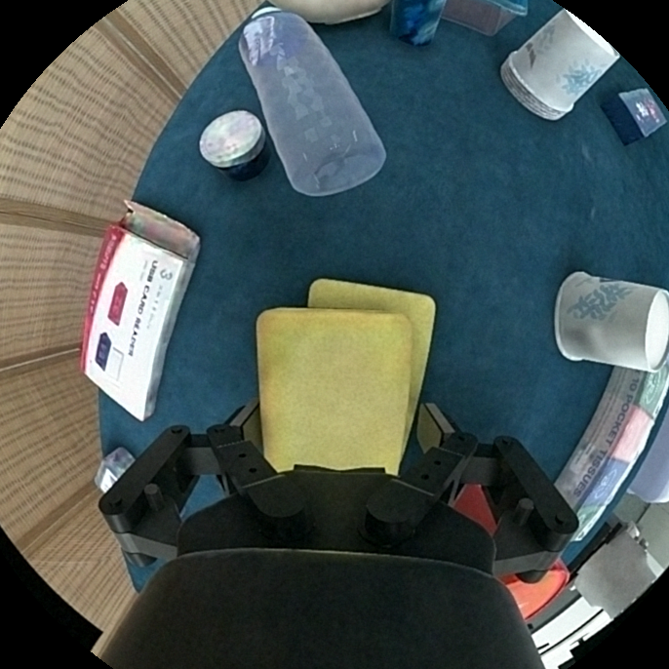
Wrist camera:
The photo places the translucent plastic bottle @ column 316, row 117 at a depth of 10.5 cm.
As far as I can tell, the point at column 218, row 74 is 14.8 cm from the camera.
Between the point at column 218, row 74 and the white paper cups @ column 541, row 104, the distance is 27.7 cm.
